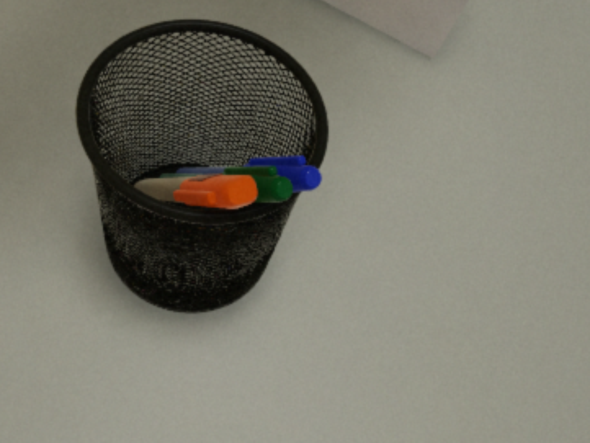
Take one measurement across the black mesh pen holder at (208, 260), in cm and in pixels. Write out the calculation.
True size: about 12.0 cm
Edges: (177, 19), (244, 295)
Size in pixels = sqrt((244 - 177)^2 + (295 - 19)^2) = 284 px
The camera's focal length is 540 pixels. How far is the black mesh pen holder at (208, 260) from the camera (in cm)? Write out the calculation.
Depth = focal length * true size / size in pixels = 540 * 12.0 / 284 = 22.8 cm
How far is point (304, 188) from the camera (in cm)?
16.6
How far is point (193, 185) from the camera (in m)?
0.185
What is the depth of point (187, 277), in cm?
22.2
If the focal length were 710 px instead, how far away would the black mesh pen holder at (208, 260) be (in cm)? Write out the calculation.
Depth = focal length * true size / size in pixels = 710 * 12.0 / 284 = 30.0 cm
